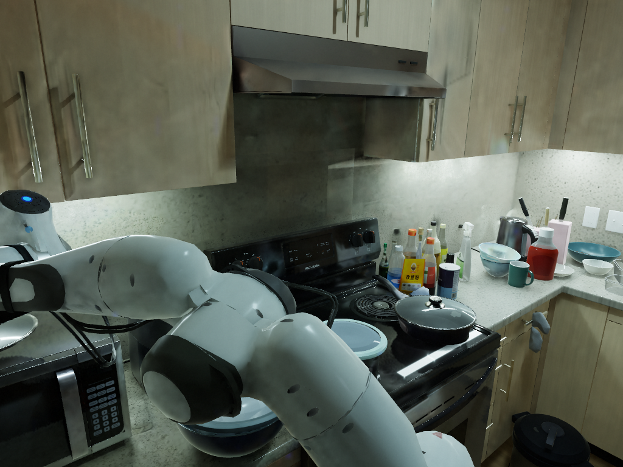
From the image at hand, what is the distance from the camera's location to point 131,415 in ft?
3.70

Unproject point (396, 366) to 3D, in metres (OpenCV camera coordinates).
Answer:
(0.252, 0.394, 1.266)

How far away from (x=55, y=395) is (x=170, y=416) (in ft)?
1.95

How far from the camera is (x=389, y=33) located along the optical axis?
136.4 cm

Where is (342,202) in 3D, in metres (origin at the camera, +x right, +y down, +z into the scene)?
(0.132, -0.130, 1.811)

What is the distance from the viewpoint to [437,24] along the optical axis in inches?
58.84

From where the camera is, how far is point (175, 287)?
0.49 meters

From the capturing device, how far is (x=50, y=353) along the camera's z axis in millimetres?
900

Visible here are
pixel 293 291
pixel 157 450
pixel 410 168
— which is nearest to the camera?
pixel 157 450

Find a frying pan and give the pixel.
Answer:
[442,340]

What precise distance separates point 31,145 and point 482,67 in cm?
159.9

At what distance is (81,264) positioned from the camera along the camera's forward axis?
1.754ft

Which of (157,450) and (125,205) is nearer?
(157,450)

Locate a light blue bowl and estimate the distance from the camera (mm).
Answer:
(501, 259), 2017 mm

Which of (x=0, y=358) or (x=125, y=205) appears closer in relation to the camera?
(x=0, y=358)

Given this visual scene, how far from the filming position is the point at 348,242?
1.71m

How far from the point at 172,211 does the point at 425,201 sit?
4.268 feet

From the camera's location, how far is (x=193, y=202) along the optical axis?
1.39m

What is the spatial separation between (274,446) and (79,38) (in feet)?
3.23
